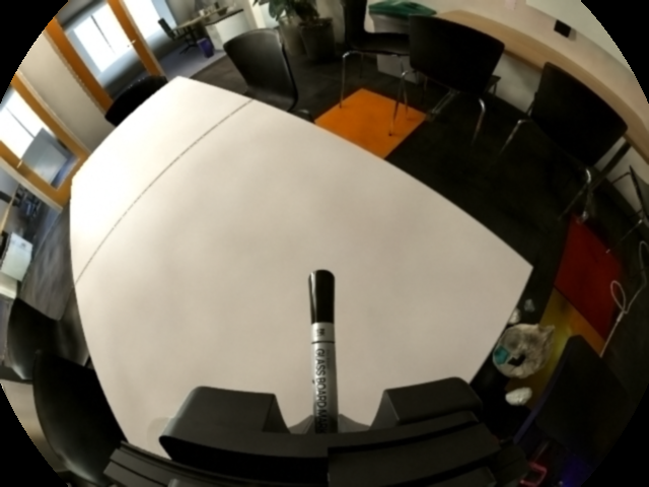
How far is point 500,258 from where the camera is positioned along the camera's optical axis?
313mm

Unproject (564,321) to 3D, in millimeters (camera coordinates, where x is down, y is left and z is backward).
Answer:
(408, -1262, -787)

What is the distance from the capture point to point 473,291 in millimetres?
302

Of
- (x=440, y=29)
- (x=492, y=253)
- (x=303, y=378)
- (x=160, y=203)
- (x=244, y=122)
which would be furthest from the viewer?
(x=440, y=29)

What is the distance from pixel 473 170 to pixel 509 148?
467 mm

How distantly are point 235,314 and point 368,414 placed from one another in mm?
238

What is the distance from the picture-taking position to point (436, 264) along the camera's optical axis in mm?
328

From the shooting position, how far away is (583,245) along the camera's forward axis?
908 mm

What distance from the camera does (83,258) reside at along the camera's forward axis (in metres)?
0.460

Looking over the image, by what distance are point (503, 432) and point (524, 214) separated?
1.138 m

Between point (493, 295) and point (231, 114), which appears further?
point (231, 114)

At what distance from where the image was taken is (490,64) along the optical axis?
67.2cm

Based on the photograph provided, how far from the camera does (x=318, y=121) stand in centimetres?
157.3

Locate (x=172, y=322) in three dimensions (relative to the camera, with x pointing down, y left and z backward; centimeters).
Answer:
(13.5, 26.1, -34.8)

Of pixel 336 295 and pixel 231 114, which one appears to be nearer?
pixel 336 295

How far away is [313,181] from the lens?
0.421 meters

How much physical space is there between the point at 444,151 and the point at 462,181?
242 mm

